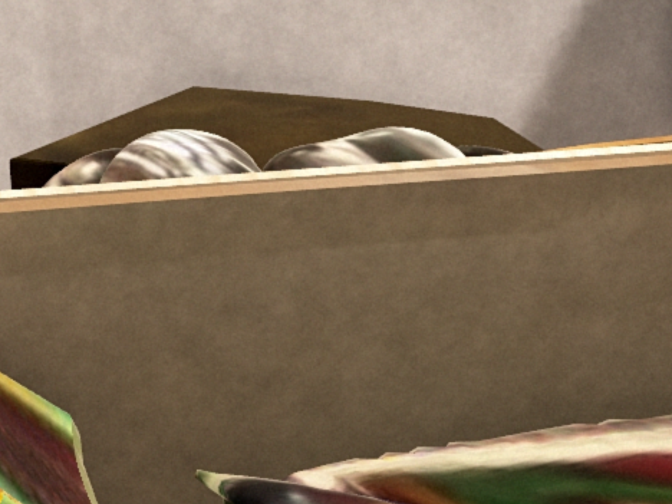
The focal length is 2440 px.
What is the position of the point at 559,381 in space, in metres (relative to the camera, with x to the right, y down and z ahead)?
(0.044, 0.025, 0.477)

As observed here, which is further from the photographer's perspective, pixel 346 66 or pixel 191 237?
pixel 346 66

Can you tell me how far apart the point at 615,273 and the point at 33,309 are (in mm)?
111

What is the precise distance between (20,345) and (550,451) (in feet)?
0.327

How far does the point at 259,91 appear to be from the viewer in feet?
2.433

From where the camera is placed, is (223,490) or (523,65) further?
(523,65)

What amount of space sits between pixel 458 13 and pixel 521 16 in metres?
0.020

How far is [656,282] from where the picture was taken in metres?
0.472

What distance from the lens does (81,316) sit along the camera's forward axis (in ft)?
1.482

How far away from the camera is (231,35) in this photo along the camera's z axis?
29.05 inches

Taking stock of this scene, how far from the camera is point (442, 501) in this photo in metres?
0.423

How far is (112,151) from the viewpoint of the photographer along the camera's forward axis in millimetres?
637

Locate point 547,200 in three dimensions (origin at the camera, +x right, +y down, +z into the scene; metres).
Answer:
(0.040, -0.010, 0.460)

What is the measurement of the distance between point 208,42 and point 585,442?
325 mm

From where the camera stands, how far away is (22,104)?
72.5 cm

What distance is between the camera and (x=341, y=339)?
0.464 m

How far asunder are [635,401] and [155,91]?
28.8 centimetres

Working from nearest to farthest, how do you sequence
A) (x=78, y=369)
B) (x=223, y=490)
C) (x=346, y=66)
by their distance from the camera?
(x=223, y=490) < (x=78, y=369) < (x=346, y=66)

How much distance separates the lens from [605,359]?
47.7cm

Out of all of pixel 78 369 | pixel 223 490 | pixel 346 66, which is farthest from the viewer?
pixel 346 66

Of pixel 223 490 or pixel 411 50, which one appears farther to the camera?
pixel 411 50

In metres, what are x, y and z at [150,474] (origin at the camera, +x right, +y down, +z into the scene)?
(-0.036, 0.043, 0.469)
